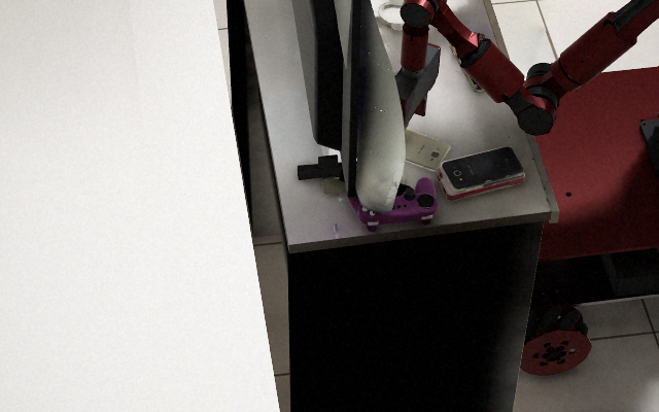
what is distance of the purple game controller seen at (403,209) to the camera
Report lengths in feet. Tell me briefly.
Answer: Close to 9.6 feet.
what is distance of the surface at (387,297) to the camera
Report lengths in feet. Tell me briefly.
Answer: Close to 10.2 feet.
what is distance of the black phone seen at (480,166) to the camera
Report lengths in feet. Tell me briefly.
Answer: Close to 9.9 feet.
